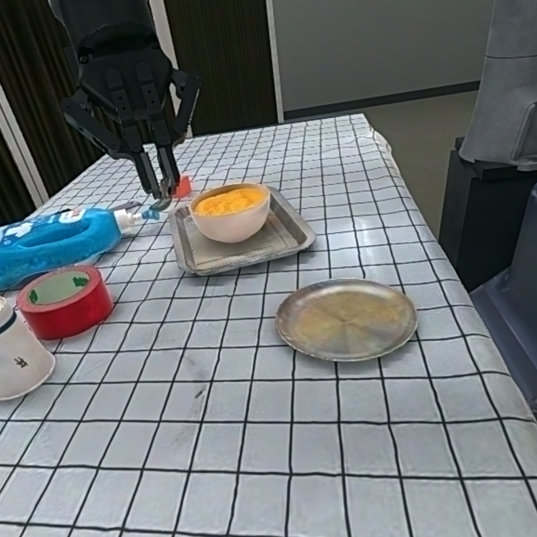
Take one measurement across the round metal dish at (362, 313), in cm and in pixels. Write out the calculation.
Physical span ≈ 13.6 cm
Edges: (275, 319), (417, 319)
Span in pixels = 417 - 275 = 142 px
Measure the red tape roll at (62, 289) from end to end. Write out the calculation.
Physical span ≈ 9.7 cm
Edges: (26, 322), (104, 282)
Span in pixels = √((104 - 26)² + (322 - 282)²) = 88 px
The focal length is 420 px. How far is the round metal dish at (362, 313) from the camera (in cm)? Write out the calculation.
Depth = focal length × physical span / span in pixels = 420 × 13.6 / 142 = 40.2 cm
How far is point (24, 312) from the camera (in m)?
0.46
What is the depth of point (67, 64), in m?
1.07
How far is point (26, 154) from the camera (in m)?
1.09
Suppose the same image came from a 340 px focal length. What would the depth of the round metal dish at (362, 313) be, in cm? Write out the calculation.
Depth = focal length × physical span / span in pixels = 340 × 13.6 / 142 = 32.6 cm
